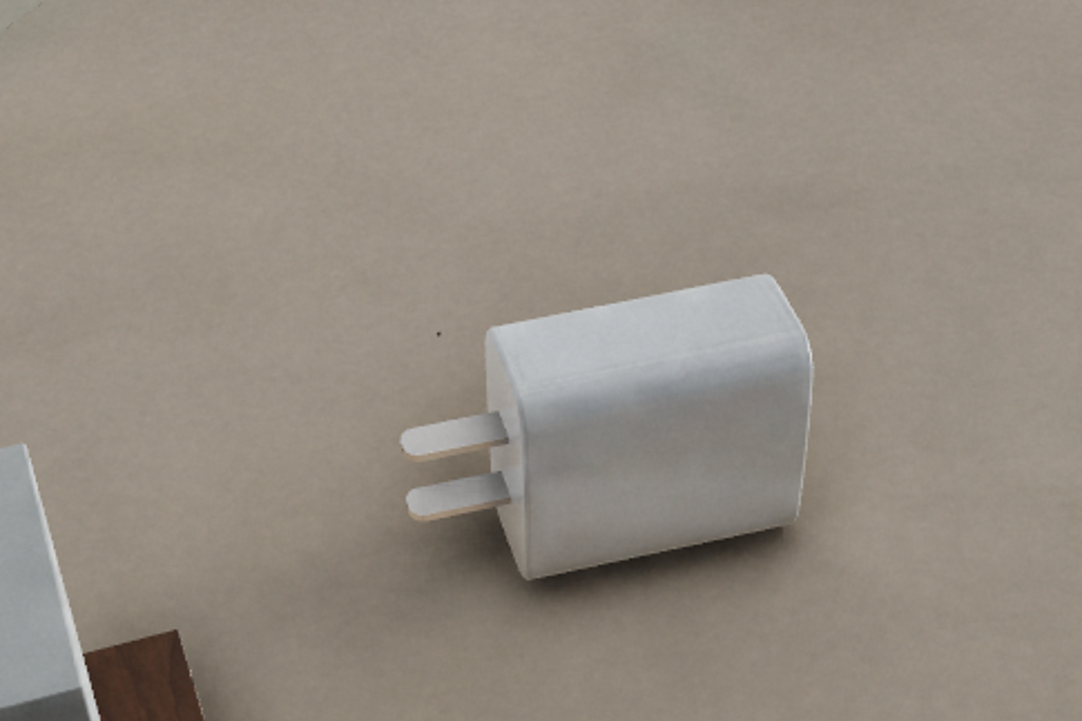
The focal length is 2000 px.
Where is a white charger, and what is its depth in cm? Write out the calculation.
Pixel: (730, 376)
Endpoints: (584, 308), (634, 557)
Span in the image = sqrt((634 - 584)^2 + (557 - 308)^2) = 254 px
Physical span ≈ 4.1 cm
Distance from the camera = focal length * physical span / span in the image = 2000 * 4.1 / 254 = 32.3 cm
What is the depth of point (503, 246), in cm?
38.5
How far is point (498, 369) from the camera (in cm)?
30.0
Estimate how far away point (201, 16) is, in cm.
45.6
